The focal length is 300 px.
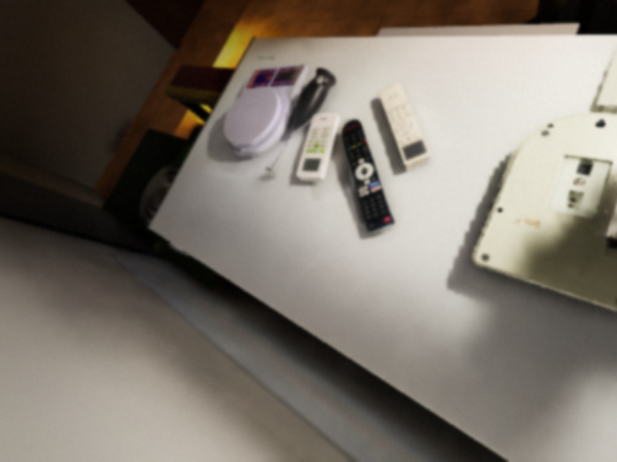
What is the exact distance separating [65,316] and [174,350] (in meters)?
0.181

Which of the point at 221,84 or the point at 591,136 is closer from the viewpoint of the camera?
the point at 591,136

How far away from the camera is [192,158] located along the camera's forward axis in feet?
2.547

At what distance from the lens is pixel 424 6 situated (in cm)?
166.0

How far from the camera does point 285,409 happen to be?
55.2cm

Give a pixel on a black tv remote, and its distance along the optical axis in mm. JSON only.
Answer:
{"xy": [372, 199], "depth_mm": 480}

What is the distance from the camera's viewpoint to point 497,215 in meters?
0.367

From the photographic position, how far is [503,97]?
0.447 meters

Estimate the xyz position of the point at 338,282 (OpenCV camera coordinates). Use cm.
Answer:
(5.0, 8.2, 48.3)

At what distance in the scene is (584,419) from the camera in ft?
0.988

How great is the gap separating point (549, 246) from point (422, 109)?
11.68 inches

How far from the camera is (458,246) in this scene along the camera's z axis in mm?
412

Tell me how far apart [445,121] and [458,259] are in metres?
0.227

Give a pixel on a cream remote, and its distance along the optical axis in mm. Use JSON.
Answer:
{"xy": [415, 155], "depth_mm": 466}

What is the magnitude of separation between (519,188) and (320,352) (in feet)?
2.703

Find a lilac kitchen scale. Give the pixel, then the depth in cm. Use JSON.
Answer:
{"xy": [244, 133], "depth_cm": 64.6}

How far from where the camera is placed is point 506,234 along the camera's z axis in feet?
1.170

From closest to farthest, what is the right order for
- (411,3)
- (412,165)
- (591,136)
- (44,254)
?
(591,136) → (412,165) → (44,254) → (411,3)

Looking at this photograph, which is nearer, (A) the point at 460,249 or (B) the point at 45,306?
(A) the point at 460,249

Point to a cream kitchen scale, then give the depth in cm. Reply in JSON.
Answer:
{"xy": [545, 192], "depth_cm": 35.0}

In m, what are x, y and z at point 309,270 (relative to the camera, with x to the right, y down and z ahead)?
(0.004, 0.067, 0.515)
